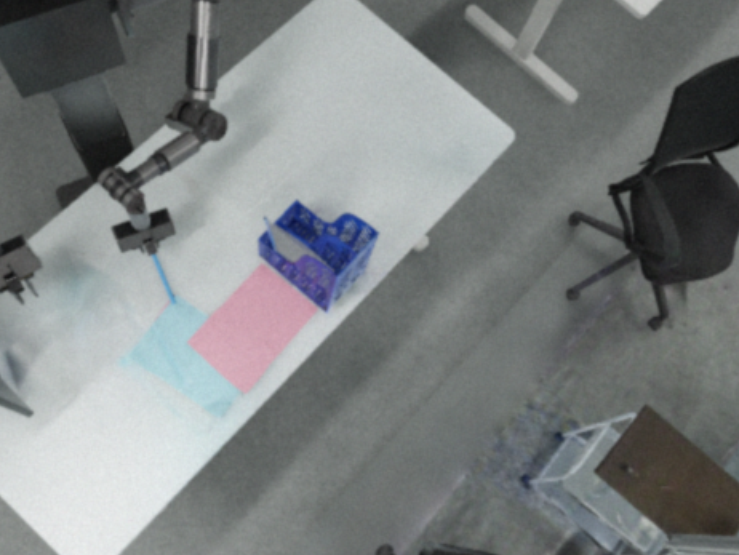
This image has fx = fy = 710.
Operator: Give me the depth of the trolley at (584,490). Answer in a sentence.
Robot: The camera depth at the trolley at (584,490) is 2.40 metres.
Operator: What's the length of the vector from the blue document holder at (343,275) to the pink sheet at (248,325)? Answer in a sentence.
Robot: The vector from the blue document holder at (343,275) to the pink sheet at (248,325) has a length of 0.35 metres.
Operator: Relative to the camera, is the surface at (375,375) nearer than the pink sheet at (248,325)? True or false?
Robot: False
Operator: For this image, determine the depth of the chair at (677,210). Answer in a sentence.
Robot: The camera sees the chair at (677,210) at a depth of 2.57 metres.
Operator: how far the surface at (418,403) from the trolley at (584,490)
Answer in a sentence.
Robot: The direct distance between the surface at (418,403) and the trolley at (584,490) works out to 0.69 metres.
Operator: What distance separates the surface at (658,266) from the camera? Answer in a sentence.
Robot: The camera is separated from the surface at (658,266) by 2.49 metres.
